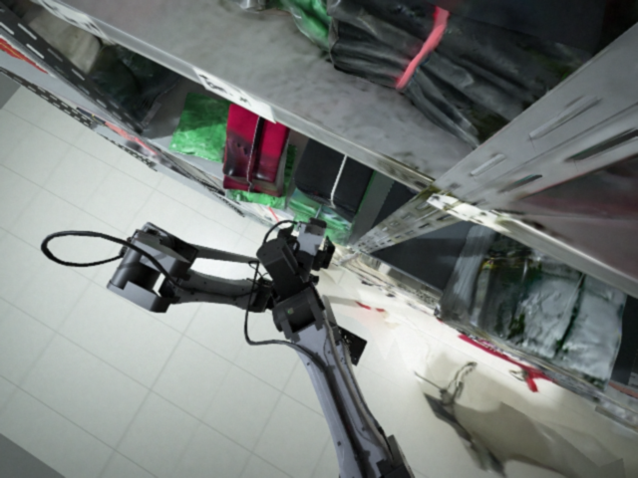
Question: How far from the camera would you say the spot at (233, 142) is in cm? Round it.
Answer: 62 centimeters

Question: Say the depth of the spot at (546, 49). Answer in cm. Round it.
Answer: 13 centimeters

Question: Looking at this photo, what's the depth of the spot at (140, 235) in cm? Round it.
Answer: 53 centimeters

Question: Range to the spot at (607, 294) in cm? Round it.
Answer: 47 centimeters

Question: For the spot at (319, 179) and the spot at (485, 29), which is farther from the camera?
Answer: the spot at (319, 179)

